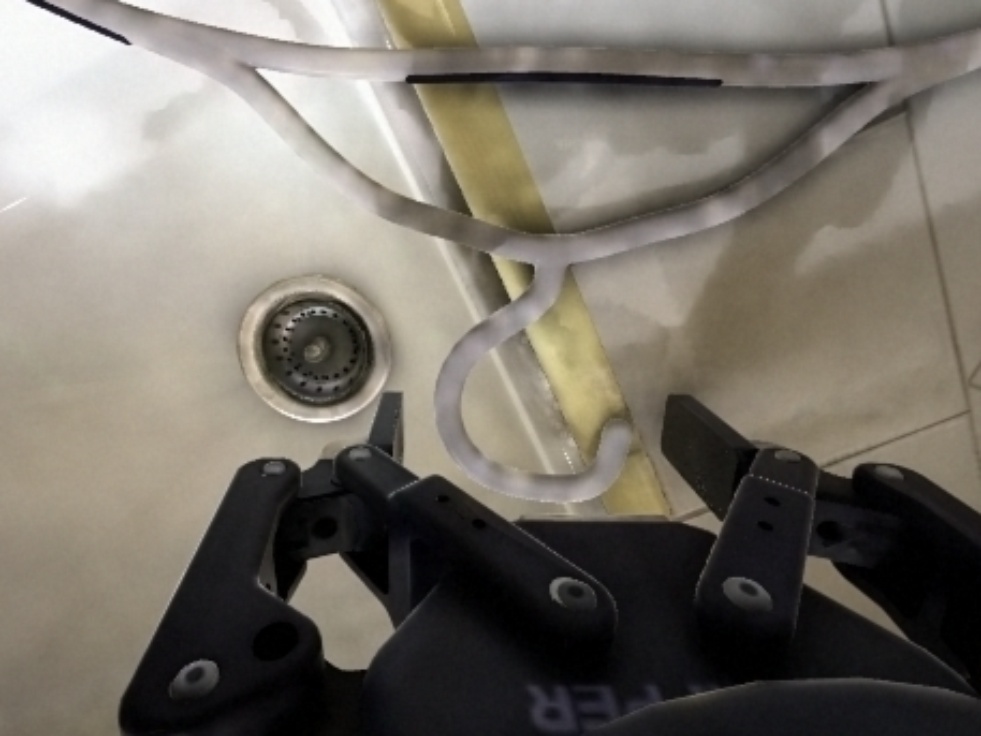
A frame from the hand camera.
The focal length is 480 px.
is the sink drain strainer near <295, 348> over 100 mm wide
no
